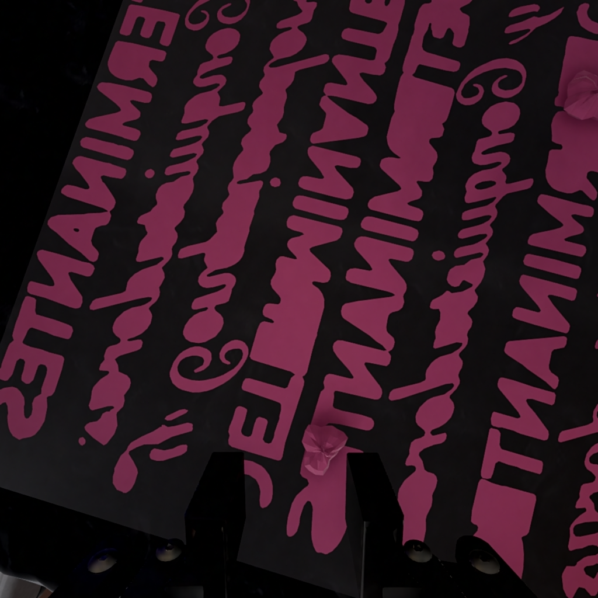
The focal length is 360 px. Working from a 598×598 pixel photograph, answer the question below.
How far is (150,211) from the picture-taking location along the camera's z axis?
0.137 meters

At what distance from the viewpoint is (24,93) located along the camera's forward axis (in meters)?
0.146

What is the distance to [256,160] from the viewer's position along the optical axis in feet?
0.455

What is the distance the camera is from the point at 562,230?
0.442 feet

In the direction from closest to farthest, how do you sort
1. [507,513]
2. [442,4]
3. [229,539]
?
[229,539], [507,513], [442,4]

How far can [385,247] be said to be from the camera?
135mm

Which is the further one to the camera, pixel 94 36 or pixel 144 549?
pixel 94 36

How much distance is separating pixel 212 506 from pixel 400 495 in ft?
0.272

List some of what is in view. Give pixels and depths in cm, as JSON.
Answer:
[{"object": "crumpled pink scrap", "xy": [321, 439], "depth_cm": 12.1}]

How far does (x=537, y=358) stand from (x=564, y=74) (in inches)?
4.37

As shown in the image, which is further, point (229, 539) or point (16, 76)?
point (16, 76)

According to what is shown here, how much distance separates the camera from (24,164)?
14.2 cm

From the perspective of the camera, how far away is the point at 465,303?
0.132 m

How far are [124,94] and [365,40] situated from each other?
0.320ft

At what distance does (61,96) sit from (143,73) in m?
0.035

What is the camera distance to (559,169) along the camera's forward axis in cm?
13.7

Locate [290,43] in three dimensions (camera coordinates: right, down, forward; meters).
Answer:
(-0.003, -0.101, 0.144)

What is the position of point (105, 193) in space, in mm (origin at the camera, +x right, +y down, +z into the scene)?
(-74, -40, 138)
